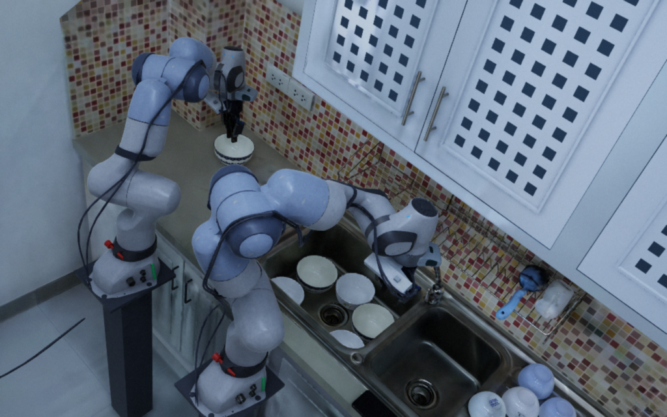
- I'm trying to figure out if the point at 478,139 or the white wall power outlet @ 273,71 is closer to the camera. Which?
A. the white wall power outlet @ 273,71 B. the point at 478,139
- B
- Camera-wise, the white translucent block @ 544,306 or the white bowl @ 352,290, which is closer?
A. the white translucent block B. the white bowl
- A
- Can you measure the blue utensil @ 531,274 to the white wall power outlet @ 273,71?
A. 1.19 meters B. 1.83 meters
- A
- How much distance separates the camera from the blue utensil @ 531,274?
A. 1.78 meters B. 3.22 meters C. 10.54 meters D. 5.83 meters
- A
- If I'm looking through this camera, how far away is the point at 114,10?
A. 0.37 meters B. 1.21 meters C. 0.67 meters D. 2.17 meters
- D
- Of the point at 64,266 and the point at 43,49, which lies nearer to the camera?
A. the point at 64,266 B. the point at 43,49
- B
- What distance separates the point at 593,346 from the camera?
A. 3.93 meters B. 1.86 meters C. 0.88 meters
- B
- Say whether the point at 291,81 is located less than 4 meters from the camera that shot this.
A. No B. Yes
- B
